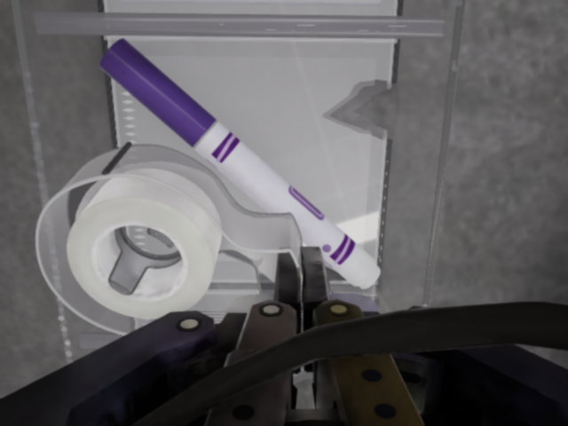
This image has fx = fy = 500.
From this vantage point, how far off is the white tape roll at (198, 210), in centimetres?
14.6 cm
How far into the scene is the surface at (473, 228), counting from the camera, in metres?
0.221 m
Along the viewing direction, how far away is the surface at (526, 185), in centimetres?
21.6 cm
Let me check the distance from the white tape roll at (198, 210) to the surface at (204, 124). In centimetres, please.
5.5 cm
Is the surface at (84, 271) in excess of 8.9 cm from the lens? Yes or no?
yes
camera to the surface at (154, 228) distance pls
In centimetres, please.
14.0 cm
